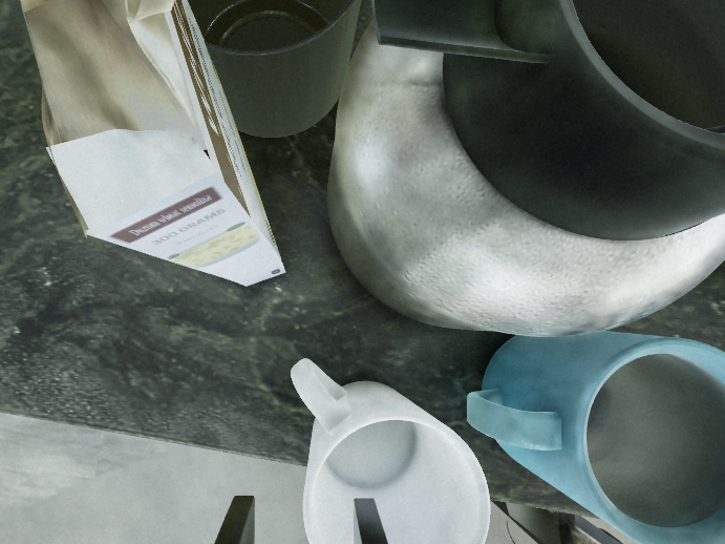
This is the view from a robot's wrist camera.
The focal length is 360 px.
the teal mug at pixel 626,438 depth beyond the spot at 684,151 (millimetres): 137
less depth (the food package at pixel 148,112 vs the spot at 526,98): spot at 526,98
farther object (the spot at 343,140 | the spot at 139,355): spot at 139,355
